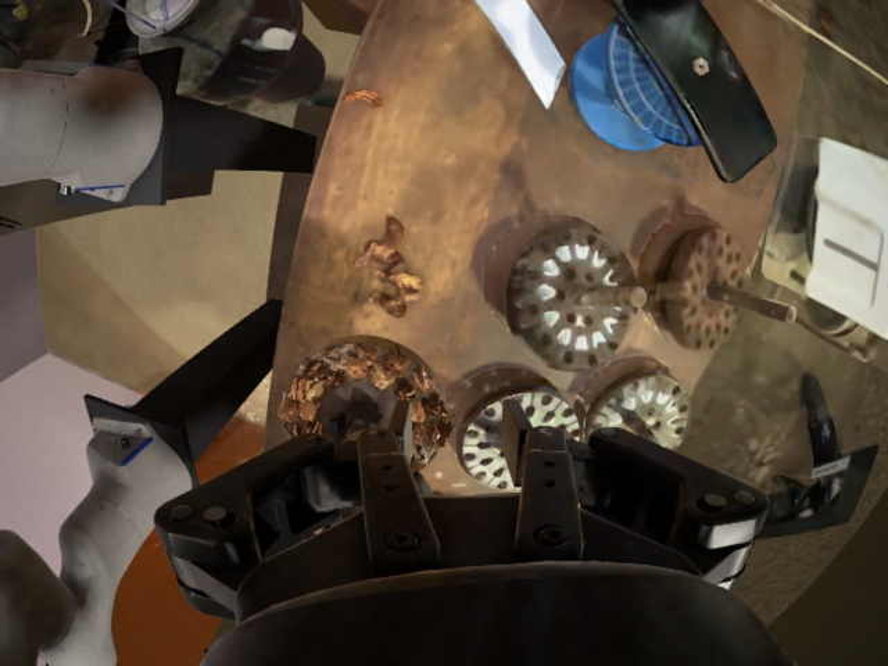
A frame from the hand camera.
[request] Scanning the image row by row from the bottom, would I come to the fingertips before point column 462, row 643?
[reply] No.
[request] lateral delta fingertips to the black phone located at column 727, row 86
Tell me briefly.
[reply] 23.1cm to the right.
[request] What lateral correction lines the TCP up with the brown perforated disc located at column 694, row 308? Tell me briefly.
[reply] 27.8cm to the right or so.
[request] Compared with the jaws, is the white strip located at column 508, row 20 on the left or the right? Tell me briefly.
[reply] Easy: right.
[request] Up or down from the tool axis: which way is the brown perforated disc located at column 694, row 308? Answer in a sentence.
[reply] You'd move up.
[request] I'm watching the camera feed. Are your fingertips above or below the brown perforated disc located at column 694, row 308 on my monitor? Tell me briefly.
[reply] In the image, the fingertips are below the brown perforated disc located at column 694, row 308.
